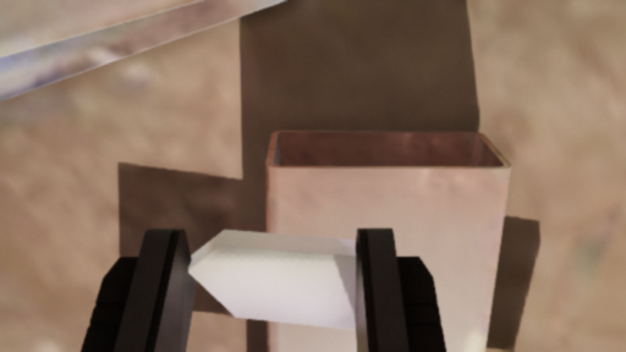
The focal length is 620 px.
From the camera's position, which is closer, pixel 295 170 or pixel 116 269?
pixel 116 269

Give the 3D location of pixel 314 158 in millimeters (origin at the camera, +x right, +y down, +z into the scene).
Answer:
(1, -7, 228)

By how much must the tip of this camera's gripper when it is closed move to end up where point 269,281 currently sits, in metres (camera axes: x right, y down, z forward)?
(-0.001, 0.001, 0.004)

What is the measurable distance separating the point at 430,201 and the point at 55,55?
135mm

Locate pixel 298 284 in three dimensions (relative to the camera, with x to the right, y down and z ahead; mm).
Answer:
(-3, 22, 128)

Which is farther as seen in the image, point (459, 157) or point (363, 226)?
point (459, 157)

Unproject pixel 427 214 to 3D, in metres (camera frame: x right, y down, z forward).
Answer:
(0.036, 0.012, 0.195)

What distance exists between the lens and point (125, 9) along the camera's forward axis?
19.9 centimetres

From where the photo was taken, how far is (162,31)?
0.208 metres

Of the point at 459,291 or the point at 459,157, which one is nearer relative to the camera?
the point at 459,291

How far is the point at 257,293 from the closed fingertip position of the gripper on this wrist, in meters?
0.007

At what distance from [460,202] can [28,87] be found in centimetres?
15.1

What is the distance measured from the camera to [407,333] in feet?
0.352

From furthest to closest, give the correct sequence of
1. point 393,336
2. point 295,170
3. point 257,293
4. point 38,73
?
point 38,73, point 295,170, point 257,293, point 393,336

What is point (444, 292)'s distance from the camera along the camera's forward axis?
0.673ft

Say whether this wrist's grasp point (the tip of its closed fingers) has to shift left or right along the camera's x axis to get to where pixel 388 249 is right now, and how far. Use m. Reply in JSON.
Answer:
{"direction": "right", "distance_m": 0.022}

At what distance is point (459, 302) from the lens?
206 mm

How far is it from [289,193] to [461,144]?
0.073 metres

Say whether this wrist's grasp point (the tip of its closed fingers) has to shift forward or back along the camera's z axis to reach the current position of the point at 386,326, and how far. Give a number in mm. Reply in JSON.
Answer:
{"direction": "back", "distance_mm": 20}

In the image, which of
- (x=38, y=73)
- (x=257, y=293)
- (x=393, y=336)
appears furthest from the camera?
(x=38, y=73)

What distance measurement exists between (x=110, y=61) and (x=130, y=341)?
134 mm

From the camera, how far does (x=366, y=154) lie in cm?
22.8

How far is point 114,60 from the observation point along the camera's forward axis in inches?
8.32

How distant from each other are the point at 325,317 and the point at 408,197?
0.072 m

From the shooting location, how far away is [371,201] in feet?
0.634

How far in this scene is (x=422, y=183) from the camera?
0.191 m

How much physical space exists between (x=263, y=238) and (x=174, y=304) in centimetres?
2.3
